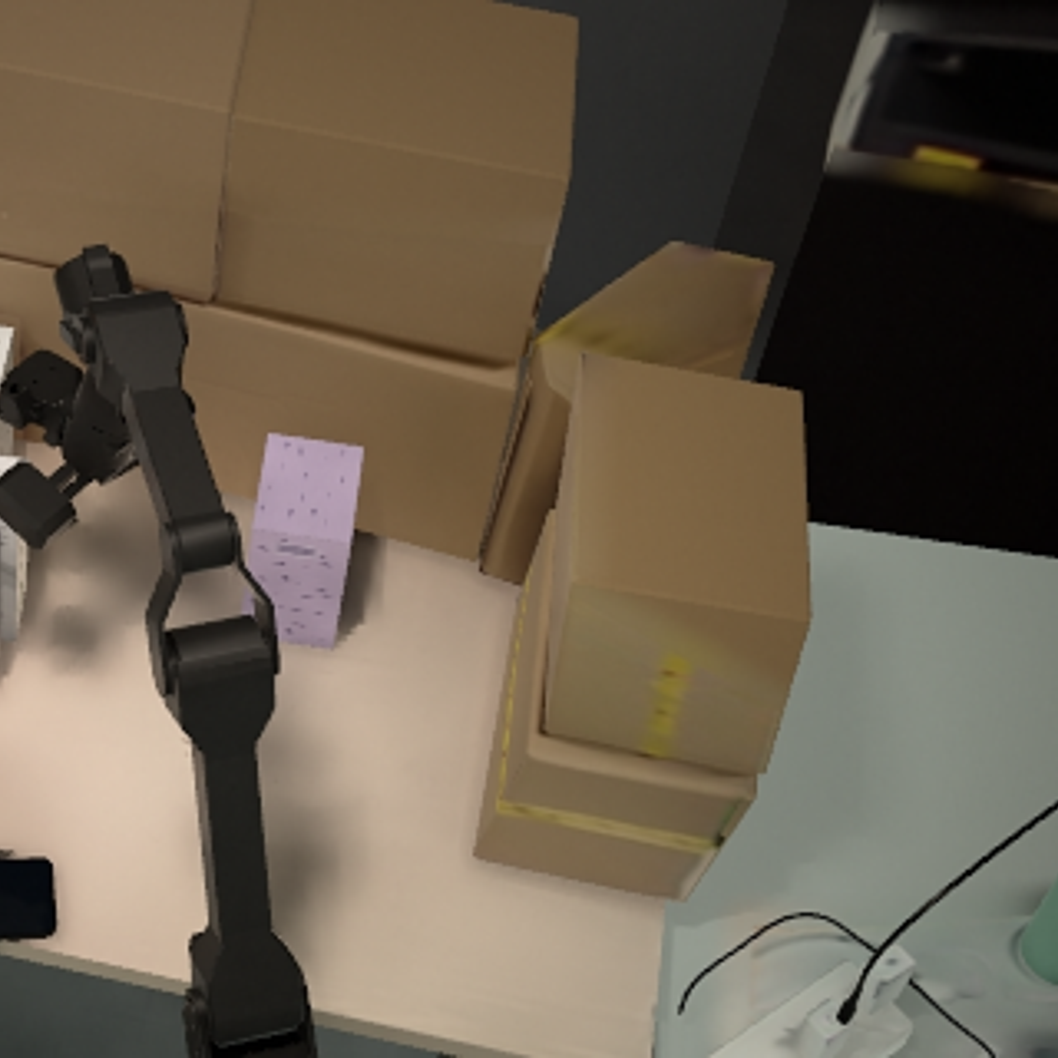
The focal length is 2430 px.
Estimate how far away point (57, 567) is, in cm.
216.1
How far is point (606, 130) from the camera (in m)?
3.137
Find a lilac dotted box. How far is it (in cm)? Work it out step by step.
Position in the image: (289, 573)
Edge pixels: (286, 640), (315, 440)
Size in pixels = √((315 - 286)² + (640 - 440)²) = 202 px
Actual size ≈ 17.8 cm
Distance from the camera = focal length · actual size / size in pixels = 2430 · 17.8 / 202 = 214.1 cm
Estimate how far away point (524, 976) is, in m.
1.921
